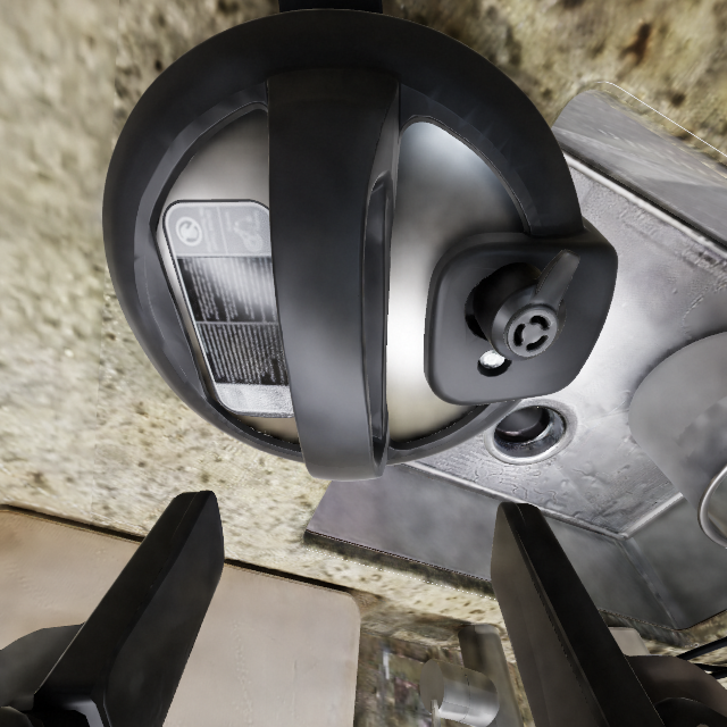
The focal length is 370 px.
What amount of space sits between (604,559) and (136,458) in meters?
0.610

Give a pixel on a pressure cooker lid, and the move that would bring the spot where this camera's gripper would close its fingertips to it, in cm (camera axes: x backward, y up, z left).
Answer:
(275,159), offset (-2.4, 9.4, 2.3)

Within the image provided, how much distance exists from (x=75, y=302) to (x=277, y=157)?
0.186 metres

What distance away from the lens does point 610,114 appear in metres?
0.199

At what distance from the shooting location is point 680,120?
0.166 metres

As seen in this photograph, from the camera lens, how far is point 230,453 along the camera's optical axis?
285mm

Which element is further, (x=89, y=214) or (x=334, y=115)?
(x=89, y=214)

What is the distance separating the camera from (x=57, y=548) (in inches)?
12.37

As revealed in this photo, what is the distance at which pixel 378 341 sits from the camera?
0.528ft

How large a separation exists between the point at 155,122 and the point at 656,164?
0.949 feet

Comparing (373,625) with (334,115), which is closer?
(334,115)

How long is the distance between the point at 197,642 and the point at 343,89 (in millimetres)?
399

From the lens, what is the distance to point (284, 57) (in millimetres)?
119

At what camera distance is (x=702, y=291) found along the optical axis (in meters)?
0.365

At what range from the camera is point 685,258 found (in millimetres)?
348

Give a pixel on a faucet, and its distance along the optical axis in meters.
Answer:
(464, 694), 0.356 meters

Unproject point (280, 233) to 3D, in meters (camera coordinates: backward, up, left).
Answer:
(-0.107, 0.038, 0.024)

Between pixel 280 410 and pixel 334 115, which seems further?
pixel 280 410

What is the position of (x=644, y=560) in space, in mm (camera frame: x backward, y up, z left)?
(-542, -290, -414)
